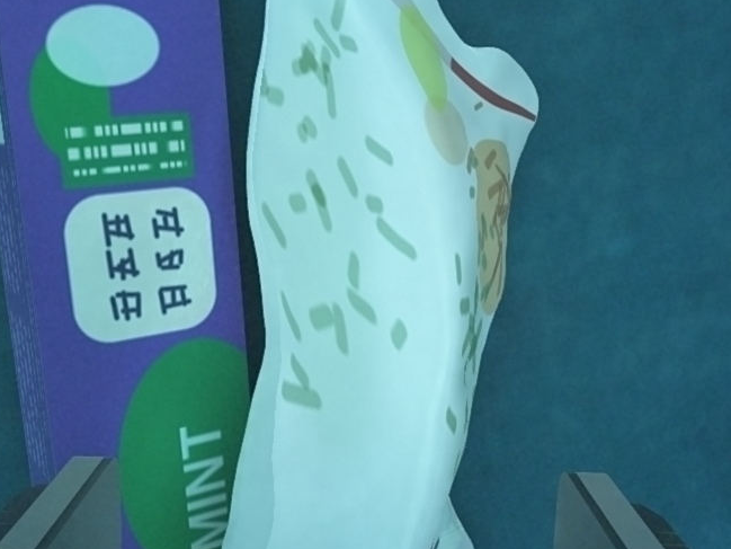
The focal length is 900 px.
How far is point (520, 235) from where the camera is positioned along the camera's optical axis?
0.294 metres

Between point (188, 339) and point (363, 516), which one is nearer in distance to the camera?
point (363, 516)

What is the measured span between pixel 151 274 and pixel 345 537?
78mm

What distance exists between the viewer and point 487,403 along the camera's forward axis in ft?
0.988

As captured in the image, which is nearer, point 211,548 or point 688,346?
point 211,548

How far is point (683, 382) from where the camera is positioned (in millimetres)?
326

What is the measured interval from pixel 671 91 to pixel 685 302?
0.240 feet

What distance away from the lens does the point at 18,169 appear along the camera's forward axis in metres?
0.194

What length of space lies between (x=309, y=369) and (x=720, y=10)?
0.203 meters

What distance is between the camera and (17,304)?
21.8 centimetres

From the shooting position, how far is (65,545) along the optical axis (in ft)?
0.395

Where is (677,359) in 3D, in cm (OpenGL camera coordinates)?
(11.1, -3.0, -32.4)

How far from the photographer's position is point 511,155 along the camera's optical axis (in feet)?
0.798

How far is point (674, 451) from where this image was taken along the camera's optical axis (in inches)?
13.02

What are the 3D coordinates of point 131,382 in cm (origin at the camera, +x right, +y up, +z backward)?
(-5.6, -2.6, -21.4)

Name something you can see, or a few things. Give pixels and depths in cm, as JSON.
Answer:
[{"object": "white snack bag", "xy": [389, 260], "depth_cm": 18.7}]

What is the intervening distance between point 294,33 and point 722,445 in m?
0.231

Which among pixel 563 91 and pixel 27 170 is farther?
pixel 563 91
